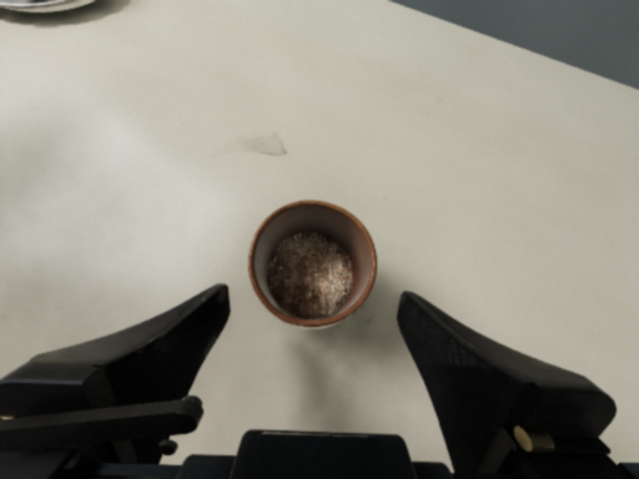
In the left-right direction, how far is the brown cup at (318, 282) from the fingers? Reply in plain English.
0.2cm right, roughly.
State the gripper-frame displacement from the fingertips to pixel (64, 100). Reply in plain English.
Looks like 27.2cm left, 14.4cm up and 15.3cm forward.
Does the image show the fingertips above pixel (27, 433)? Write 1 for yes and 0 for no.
1.
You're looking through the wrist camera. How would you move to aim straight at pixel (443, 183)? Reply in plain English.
Slide 13.7cm right and 5.9cm up.
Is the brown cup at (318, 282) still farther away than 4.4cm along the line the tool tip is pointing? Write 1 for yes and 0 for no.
0
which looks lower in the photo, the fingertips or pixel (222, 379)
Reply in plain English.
In the photo, pixel (222, 379) appears lower than the fingertips.
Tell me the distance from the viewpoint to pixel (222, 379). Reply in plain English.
14.9cm.
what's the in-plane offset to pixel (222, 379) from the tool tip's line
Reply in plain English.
Shift it 6.9cm left and 7.2cm down.
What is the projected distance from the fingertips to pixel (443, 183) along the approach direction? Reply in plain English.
12.5cm from the fingertips.
